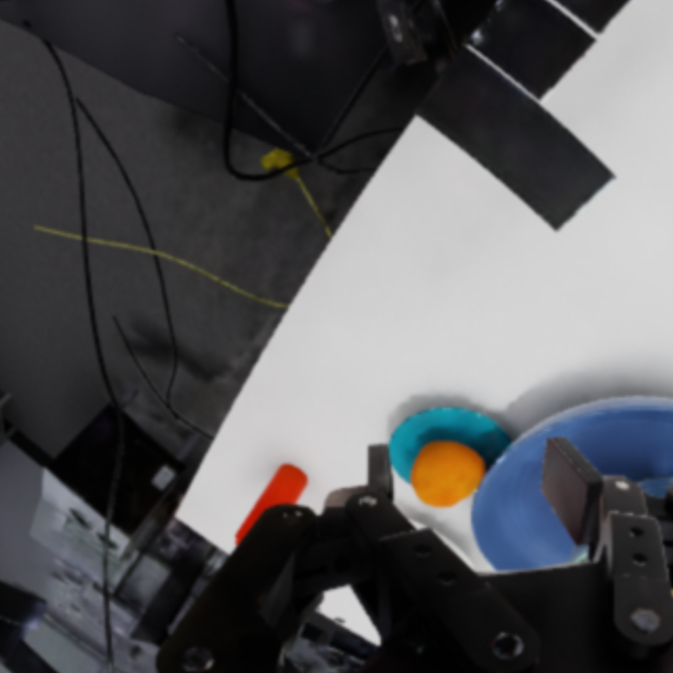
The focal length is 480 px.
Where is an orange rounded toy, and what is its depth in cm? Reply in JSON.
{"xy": [438, 484], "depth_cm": 34.3}
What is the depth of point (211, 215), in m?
1.200
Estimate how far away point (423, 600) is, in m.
0.078
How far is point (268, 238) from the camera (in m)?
1.195
